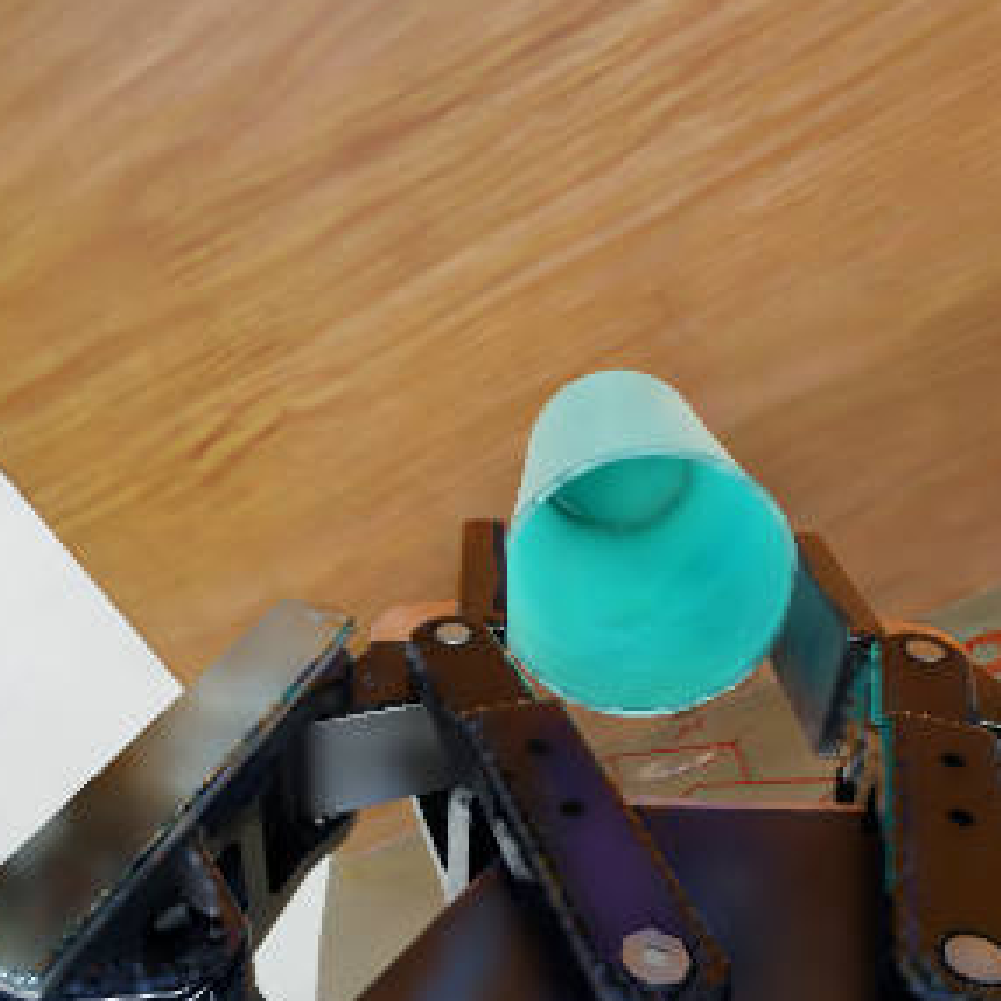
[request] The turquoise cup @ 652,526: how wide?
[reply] About 4.8 centimeters
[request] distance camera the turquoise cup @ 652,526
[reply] About 21.8 centimeters
